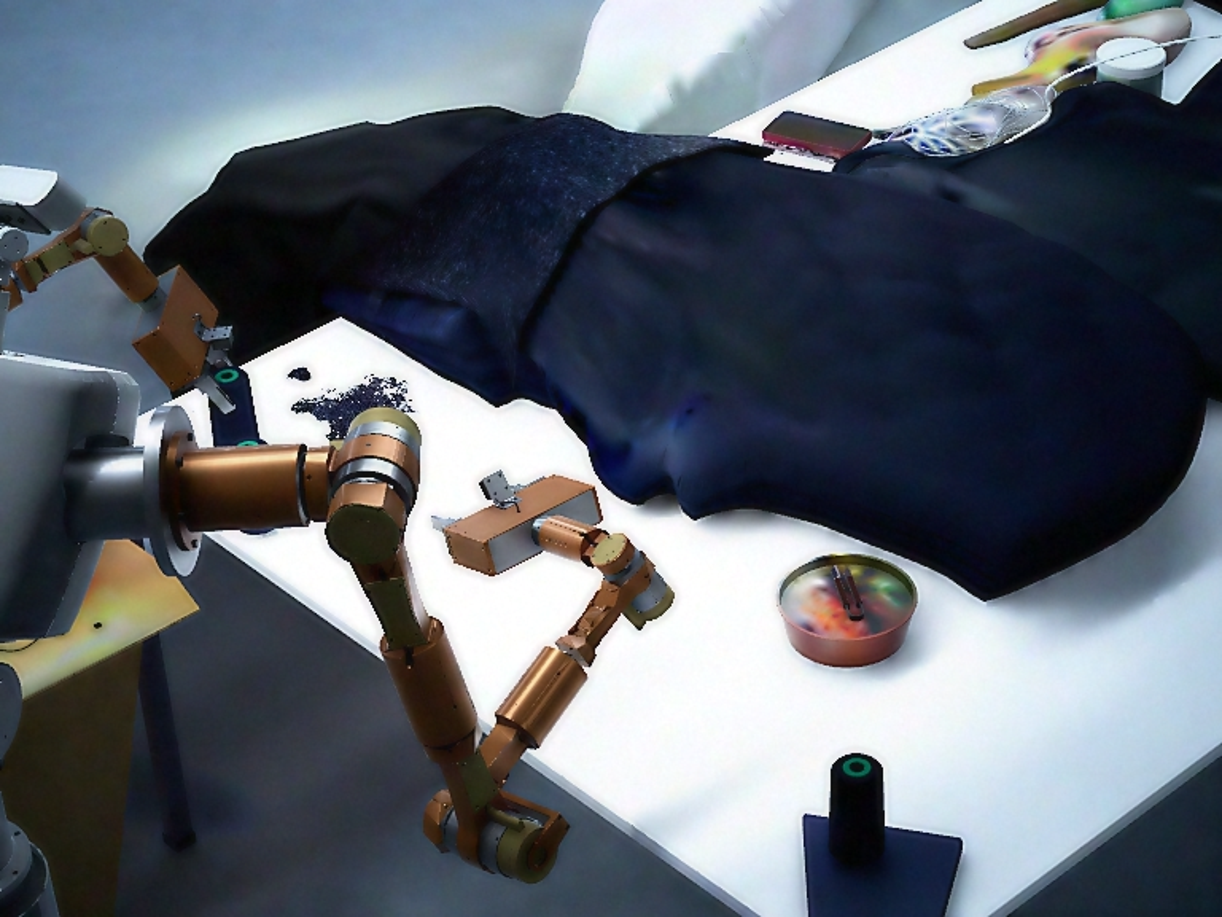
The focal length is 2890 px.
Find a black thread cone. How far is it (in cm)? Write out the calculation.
Location: (852, 784)
Endpoints: (856, 753), (856, 865)
Span in the image = 865 - 753 = 112 px
Physical span ≈ 12.1 cm
Distance from the camera = focal length × physical span / span in the image = 2890 × 12.1 / 112 = 312.2 cm
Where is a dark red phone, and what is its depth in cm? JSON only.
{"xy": [807, 128], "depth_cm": 432.3}
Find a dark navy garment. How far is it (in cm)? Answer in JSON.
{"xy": [497, 253], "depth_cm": 372.0}
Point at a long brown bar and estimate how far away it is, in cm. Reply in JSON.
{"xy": [1009, 31], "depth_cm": 458.9}
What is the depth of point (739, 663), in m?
3.343
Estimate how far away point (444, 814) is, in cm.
295.5
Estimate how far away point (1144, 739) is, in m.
3.199
